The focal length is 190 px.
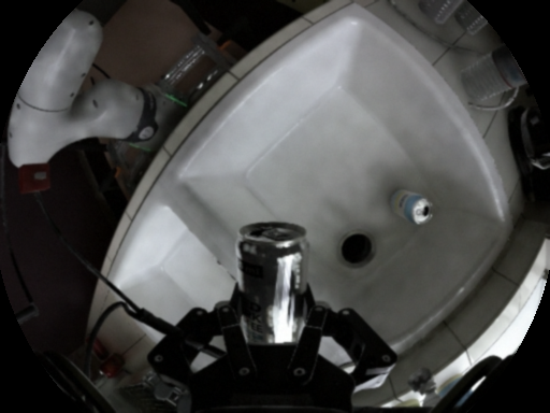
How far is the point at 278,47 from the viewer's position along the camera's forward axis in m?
0.219

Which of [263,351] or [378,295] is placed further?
[378,295]

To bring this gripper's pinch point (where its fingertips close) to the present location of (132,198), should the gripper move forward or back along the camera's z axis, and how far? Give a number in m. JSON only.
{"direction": "forward", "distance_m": 0.117}

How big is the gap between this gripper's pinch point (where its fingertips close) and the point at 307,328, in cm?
7.5

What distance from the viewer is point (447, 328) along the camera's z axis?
21.7 cm

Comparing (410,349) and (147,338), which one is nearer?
(410,349)

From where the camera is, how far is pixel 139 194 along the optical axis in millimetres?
284

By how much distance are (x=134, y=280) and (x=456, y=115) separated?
787 millimetres

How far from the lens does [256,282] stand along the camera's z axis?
12.5cm

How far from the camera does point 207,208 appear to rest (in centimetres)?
28.1

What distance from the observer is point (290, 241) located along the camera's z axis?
123 millimetres

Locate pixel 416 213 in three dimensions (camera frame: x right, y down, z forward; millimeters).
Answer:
(298, 15, 335)

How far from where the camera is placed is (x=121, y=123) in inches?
9.69

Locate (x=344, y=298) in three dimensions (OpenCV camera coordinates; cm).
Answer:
(17.3, 22.9, 42.6)

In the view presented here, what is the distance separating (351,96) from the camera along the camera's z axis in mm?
416

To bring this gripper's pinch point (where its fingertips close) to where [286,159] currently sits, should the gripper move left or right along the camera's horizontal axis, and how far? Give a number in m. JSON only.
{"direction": "right", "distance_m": 0.030}

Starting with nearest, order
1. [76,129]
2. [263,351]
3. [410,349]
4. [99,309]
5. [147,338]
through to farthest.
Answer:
[263,351] < [76,129] < [410,349] < [147,338] < [99,309]

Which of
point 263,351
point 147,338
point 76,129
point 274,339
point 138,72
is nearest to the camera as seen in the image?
point 263,351

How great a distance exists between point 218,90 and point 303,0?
4.245ft

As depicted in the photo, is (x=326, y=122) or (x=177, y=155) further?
(x=326, y=122)

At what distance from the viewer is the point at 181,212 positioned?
0.911 ft

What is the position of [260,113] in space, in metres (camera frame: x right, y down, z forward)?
(-0.024, -0.154, 0.296)

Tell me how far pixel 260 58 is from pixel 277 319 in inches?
12.38

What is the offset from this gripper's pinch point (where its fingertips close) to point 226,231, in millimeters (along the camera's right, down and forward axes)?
(-70, -41, 110)

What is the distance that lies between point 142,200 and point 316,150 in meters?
0.398

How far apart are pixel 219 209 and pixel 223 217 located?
0.061 ft

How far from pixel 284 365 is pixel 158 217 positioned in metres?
0.316
